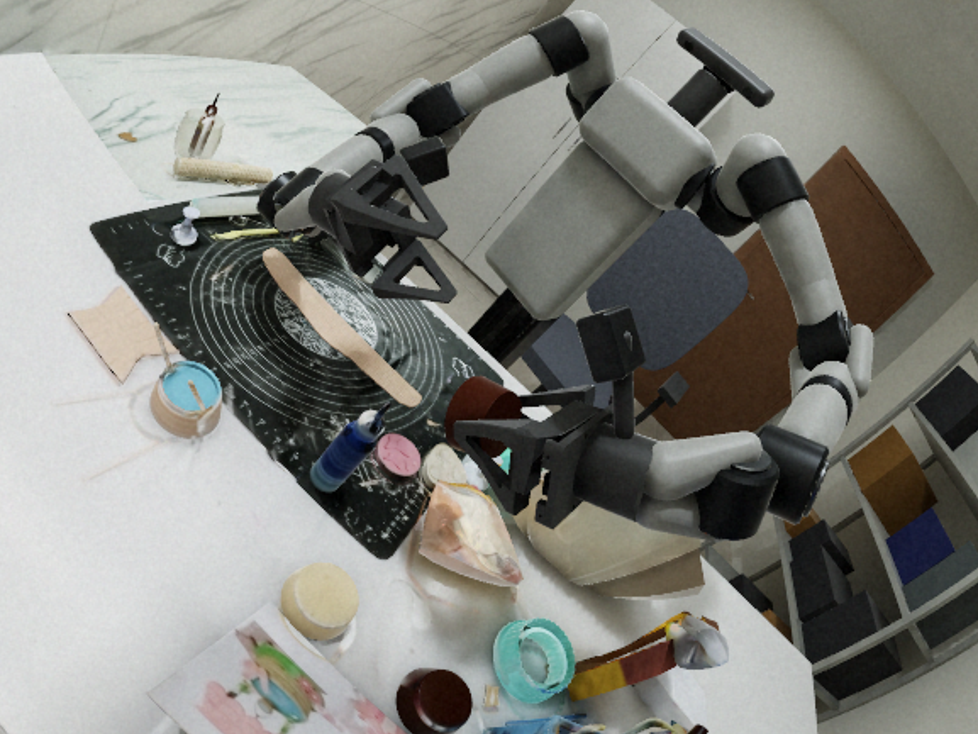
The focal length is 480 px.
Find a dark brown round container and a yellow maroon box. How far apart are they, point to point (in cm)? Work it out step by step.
Dark brown round container: pixel (487, 397), depth ≈ 36.1 cm
Yellow maroon box: pixel (694, 650), depth ≈ 36.0 cm
Difference across the image ≈ 29.6 cm
Depth difference = 36.1 - 36.0 = 0.1 cm
Total distance = sqrt(difference across the image^2 + depth difference^2) = sqrt(29.6^2 + 0.1^2) = 29.6 cm
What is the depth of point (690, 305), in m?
1.655
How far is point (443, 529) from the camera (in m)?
0.455
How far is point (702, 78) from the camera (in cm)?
59.0
